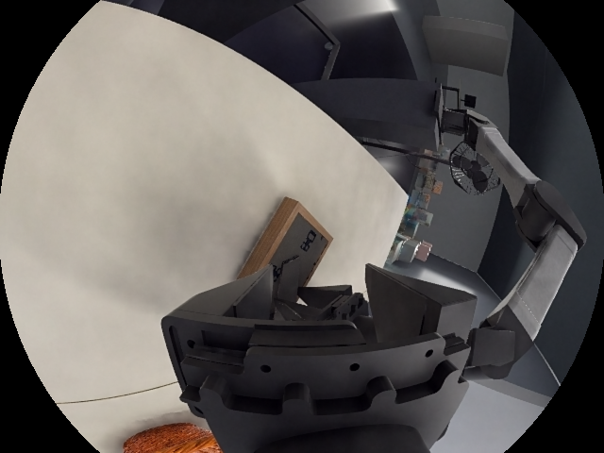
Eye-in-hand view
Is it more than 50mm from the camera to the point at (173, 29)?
Yes.

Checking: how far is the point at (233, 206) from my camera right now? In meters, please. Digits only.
0.202

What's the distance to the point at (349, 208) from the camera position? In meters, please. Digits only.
0.397

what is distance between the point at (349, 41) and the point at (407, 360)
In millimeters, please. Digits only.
2004

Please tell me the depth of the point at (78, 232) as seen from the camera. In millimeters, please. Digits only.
92

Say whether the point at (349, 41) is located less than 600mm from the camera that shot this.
No.

